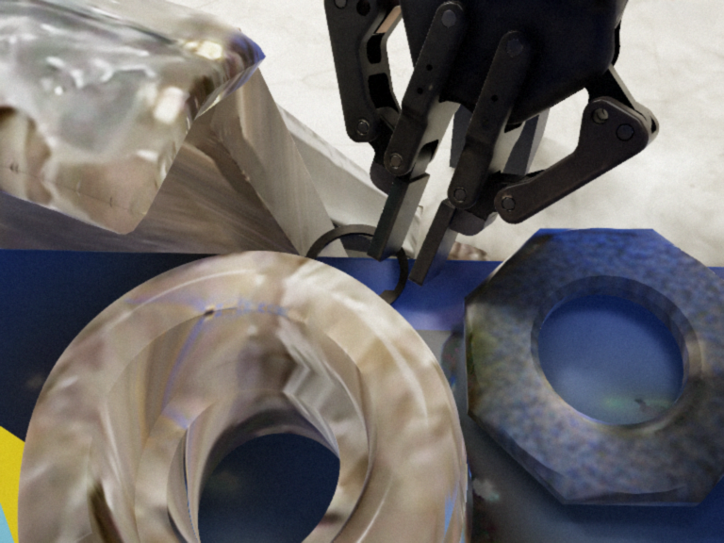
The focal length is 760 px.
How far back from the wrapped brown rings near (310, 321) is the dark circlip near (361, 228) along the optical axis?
Around 11.3 cm
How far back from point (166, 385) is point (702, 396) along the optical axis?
Around 4.0 cm
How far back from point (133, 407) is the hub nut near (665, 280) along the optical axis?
Around 7.6 cm
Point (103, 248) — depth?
Around 41.3 cm
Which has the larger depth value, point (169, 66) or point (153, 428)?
Point (153, 428)
